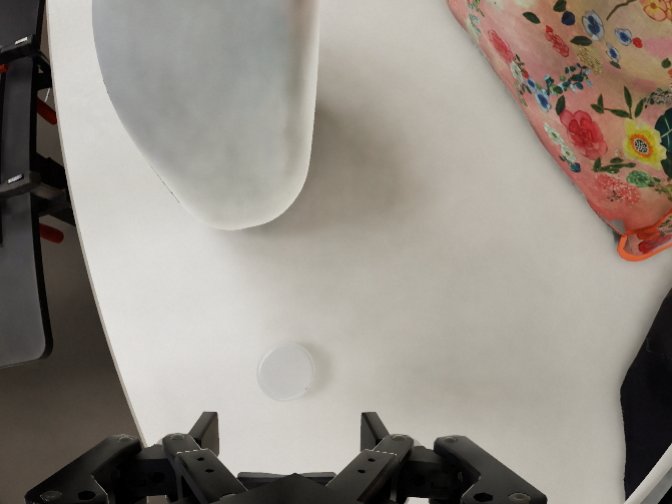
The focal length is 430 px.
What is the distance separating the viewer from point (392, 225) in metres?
0.357

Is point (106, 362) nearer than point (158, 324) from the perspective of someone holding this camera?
No

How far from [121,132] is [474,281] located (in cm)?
34.7

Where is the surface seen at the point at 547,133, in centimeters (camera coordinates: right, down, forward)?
(19.7, -11.0, 35.6)

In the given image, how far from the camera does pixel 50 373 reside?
115.8 cm

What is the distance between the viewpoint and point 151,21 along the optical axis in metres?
0.130

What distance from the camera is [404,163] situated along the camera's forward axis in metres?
0.368

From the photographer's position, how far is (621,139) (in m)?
0.282

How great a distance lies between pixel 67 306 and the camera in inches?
47.34

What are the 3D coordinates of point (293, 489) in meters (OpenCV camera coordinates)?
(-0.006, 0.038, 0.061)

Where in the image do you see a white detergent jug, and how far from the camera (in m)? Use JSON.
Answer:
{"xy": [240, 57], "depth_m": 0.149}

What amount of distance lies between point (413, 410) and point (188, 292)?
0.688 feet

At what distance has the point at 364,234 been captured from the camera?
1.162 ft

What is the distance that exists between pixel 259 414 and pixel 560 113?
1.166ft

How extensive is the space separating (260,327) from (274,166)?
0.164 m

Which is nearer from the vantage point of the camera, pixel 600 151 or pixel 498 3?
pixel 498 3

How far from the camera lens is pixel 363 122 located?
37.2cm

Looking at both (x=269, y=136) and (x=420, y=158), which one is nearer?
(x=269, y=136)
